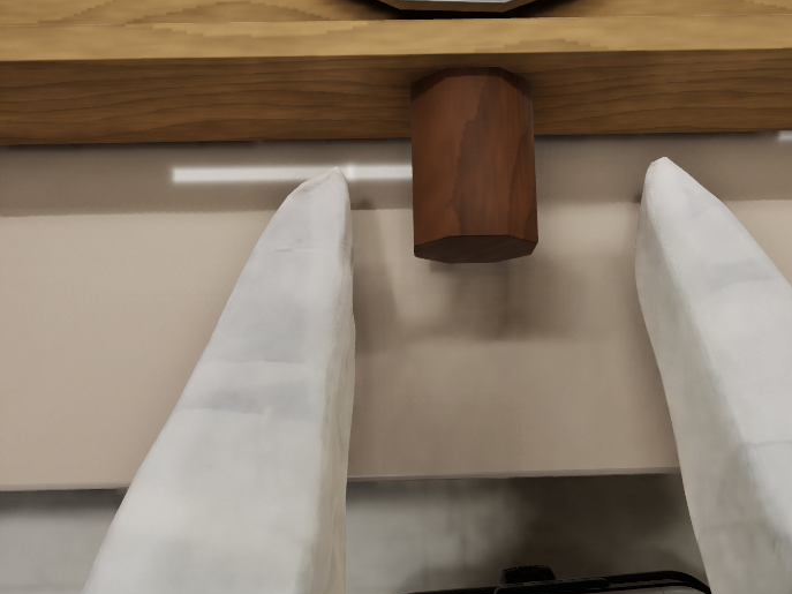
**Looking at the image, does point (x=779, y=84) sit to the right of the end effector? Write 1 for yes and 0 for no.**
1

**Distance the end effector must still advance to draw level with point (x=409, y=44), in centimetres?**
0.6 centimetres

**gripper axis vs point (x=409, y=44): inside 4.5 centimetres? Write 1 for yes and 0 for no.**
1

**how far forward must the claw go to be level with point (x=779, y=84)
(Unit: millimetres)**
12 millimetres

